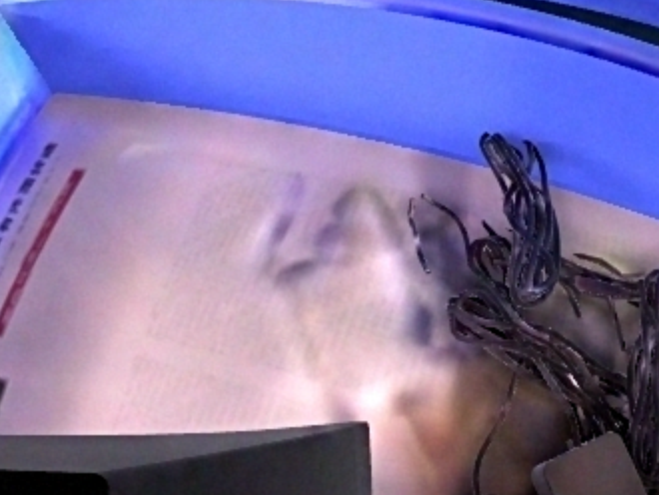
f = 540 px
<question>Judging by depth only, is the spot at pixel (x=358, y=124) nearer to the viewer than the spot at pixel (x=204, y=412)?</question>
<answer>Nope</answer>
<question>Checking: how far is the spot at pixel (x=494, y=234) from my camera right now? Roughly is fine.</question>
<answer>About 24 centimetres</answer>
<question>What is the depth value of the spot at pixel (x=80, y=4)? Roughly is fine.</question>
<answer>About 27 centimetres</answer>
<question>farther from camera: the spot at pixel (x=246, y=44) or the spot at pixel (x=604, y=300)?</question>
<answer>The spot at pixel (x=246, y=44)</answer>
